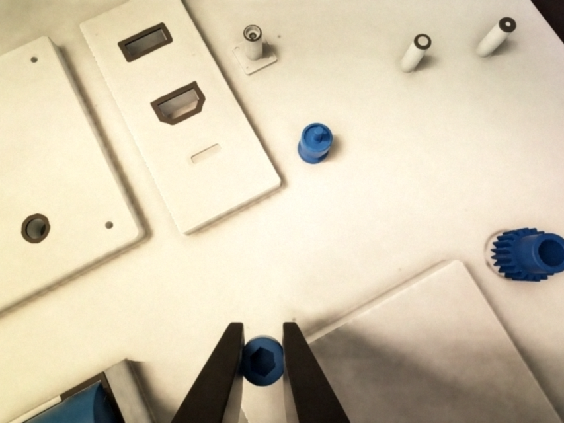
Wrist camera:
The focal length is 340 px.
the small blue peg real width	1.3 cm
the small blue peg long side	1.9 cm
